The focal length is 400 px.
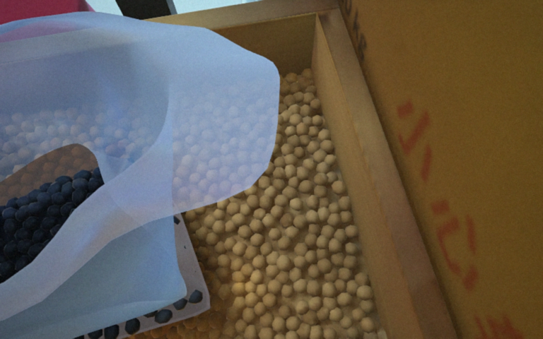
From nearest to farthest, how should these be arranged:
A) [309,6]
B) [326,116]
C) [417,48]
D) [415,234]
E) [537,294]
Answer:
1. [537,294]
2. [417,48]
3. [415,234]
4. [309,6]
5. [326,116]

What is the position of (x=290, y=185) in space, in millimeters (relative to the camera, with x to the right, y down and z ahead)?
(12, 10, 247)

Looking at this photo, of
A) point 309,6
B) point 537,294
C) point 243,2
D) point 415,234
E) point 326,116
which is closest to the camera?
point 537,294

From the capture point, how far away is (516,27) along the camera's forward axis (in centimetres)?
9.6

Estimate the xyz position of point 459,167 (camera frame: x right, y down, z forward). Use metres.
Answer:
(0.065, -0.001, 0.139)

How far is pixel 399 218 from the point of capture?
182mm

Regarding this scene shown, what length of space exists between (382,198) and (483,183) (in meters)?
0.063

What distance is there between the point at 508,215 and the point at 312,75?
0.182m

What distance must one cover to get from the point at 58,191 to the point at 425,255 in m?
0.197

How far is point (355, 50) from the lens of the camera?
0.739 ft

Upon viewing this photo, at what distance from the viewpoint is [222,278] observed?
0.241 metres

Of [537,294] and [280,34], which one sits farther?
[280,34]

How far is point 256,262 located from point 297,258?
0.080 feet

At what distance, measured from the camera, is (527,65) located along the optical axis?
0.095 m

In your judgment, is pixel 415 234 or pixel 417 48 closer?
pixel 417 48

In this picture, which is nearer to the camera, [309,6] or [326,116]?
[309,6]

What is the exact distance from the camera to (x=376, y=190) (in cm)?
18.8

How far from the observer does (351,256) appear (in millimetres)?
236

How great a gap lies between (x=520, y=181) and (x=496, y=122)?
0.017 m

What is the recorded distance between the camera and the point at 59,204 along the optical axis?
0.223 metres

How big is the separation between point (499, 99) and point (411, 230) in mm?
86

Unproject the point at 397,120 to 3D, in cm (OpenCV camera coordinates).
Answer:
(5.9, -2.3, 18.6)

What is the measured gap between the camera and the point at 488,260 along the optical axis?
0.438 ft
